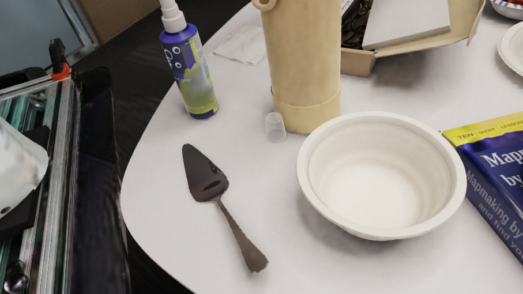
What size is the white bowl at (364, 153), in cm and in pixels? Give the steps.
Actual span ≈ 15.4 cm
Edge pixels: (296, 176), (466, 176)
Apparent span = 466 - 296 = 170 px
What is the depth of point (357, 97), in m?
0.50
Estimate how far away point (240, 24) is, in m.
0.72
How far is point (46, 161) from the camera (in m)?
0.43
